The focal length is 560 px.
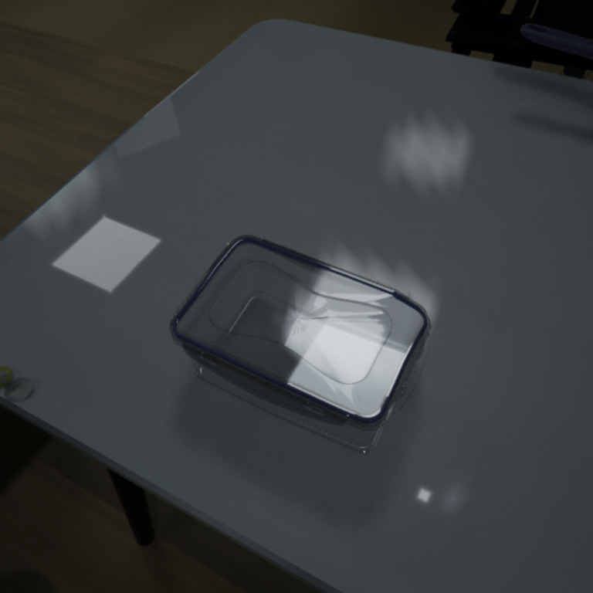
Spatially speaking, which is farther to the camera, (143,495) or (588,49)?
(143,495)

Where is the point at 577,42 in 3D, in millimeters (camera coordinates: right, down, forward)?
(340, -308, 679)

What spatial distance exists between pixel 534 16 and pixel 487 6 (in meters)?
0.170

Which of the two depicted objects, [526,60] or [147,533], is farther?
[526,60]

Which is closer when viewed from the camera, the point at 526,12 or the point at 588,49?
the point at 588,49

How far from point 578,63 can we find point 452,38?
24.0 cm

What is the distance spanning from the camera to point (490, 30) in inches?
37.62

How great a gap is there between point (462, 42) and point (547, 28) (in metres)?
0.266

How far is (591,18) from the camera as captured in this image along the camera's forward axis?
3.402ft

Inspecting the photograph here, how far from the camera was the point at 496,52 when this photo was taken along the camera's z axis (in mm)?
938

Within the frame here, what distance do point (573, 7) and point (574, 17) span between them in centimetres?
4.1

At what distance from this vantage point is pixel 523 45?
3.309 ft

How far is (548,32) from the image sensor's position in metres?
0.693

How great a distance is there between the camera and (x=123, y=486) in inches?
34.48

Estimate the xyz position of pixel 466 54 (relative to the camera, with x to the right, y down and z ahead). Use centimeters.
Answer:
(29.4, -41.8, 96.7)

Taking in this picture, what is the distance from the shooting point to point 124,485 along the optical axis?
2.867 ft

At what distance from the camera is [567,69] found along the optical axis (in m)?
1.121
